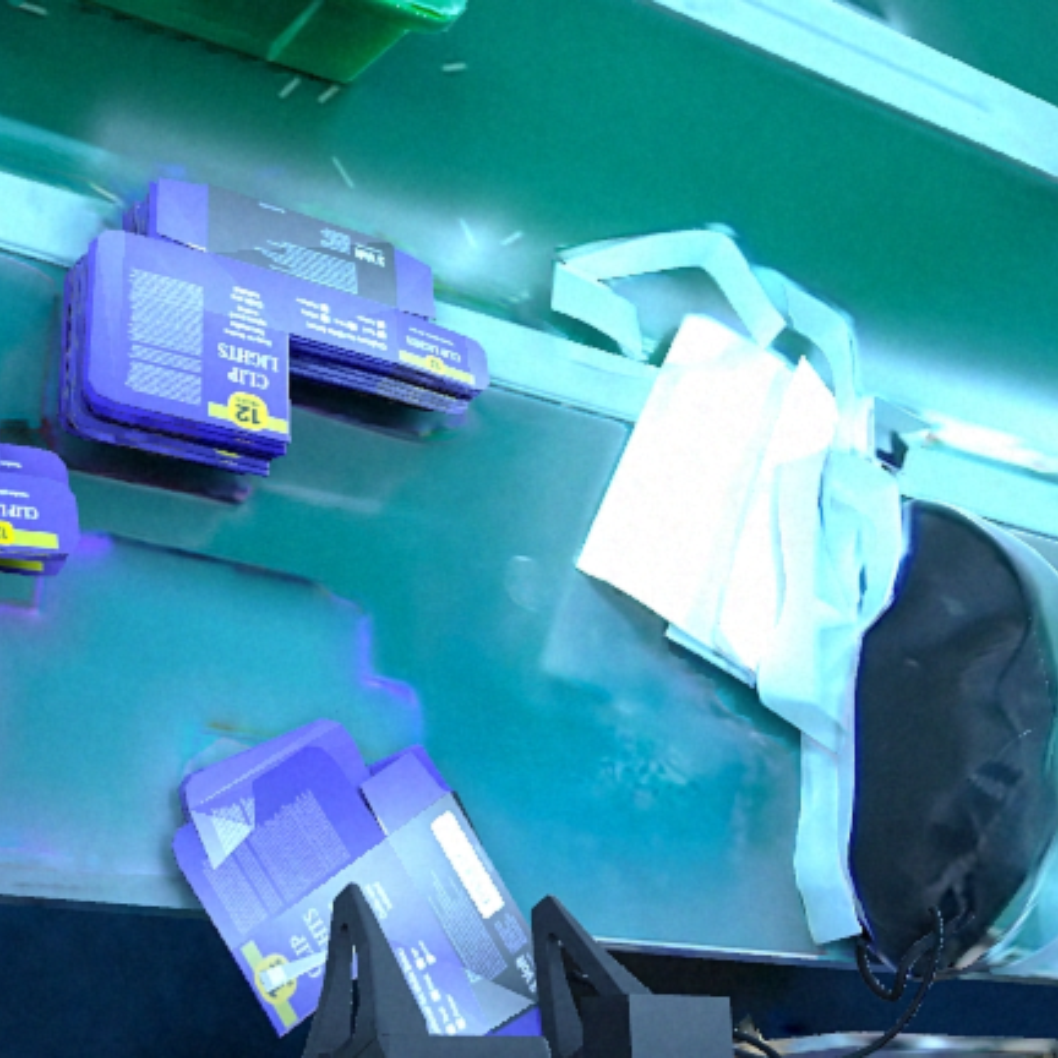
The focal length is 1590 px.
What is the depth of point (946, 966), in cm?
83.2
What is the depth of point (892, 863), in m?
0.82
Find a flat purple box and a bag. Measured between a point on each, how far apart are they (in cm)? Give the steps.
Flat purple box: at (226, 336), depth: about 72.5 cm
Bag: at (1002, 706), depth: about 86.3 cm
Offset in the image plane: about 45.1 cm
Depth offset = 86.3 - 72.5 = 13.8 cm
Straight-line distance = sqrt(offset in the image plane^2 + depth offset^2) = sqrt(45.1^2 + 13.8^2) = 47.2 cm
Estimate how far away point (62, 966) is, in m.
1.40
